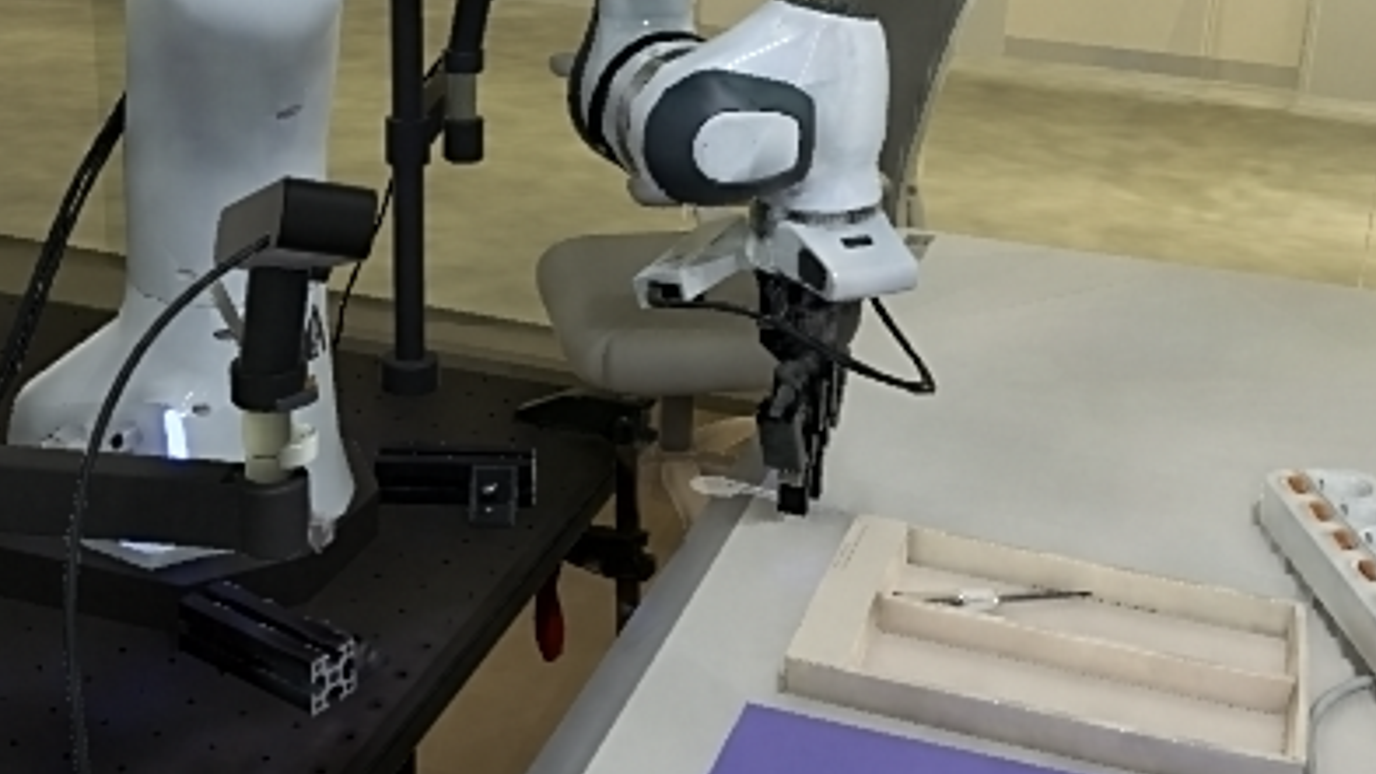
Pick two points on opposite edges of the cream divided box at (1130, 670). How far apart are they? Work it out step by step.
Physical span: about 28.6 cm
Edge pixels: (808, 605), (1309, 706)
Span in pixels = sqrt((1309 - 808)^2 + (706 - 605)^2) = 511 px
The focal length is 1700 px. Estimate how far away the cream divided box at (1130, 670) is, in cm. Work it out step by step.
Depth = focal length * physical span / span in pixels = 1700 * 28.6 / 511 = 95.1 cm
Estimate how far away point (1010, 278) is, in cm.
166.2
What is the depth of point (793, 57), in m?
1.047
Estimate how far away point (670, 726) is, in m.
0.932
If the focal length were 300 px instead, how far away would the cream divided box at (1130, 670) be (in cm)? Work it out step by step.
Depth = focal length * physical span / span in pixels = 300 * 28.6 / 511 = 16.8 cm
